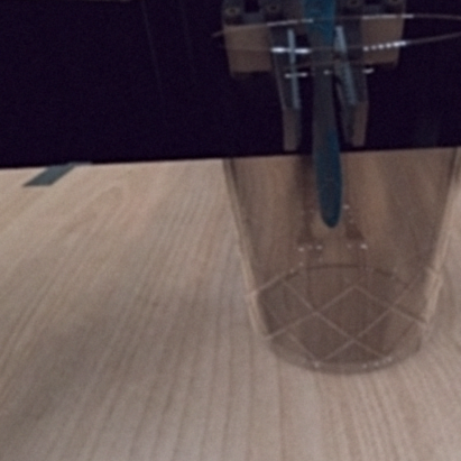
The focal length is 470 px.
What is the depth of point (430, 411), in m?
0.139
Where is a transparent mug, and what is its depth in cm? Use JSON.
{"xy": [356, 125], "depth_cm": 10.8}
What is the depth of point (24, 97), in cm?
145.4
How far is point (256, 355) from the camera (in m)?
0.165
